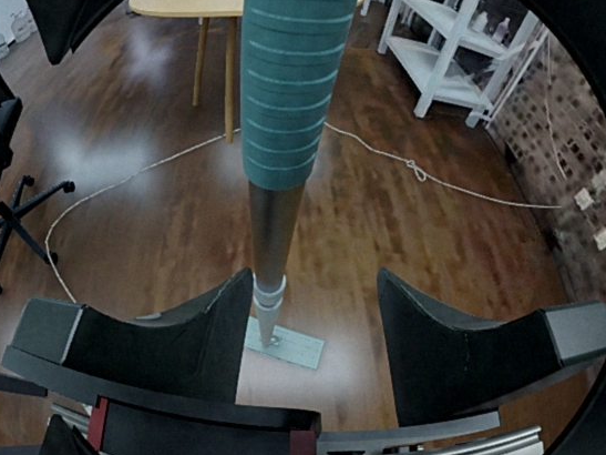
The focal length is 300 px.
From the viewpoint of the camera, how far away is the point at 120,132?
4.659 feet

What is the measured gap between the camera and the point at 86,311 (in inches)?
1.57

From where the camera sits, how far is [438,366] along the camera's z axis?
0.07 meters

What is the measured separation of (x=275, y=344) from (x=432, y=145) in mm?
1408

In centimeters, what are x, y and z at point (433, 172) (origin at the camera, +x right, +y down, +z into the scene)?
(70.3, -30.5, 148.4)

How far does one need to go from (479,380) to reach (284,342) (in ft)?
3.17

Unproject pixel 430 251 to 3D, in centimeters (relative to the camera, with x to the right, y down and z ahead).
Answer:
(55.8, 10.1, 121.5)

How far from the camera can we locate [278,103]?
6.6cm

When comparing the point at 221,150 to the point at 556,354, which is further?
the point at 221,150

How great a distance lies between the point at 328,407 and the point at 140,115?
1.76 meters

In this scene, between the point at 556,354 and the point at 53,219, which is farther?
the point at 53,219

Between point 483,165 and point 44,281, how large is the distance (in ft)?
7.96

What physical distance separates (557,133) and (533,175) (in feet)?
1.07

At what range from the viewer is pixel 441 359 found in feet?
0.23

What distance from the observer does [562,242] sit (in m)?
1.22

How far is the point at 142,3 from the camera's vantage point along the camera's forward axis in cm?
76.7

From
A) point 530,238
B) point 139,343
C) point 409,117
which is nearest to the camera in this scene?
point 139,343

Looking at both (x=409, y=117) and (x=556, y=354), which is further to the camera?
(x=409, y=117)

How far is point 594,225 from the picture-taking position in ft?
3.26

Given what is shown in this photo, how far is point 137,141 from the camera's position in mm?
1390

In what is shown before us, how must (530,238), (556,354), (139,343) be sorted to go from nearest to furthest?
1. (556,354)
2. (139,343)
3. (530,238)

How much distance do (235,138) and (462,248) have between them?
4.055 feet

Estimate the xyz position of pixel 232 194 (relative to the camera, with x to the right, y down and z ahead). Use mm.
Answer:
(-307, -143, 1259)
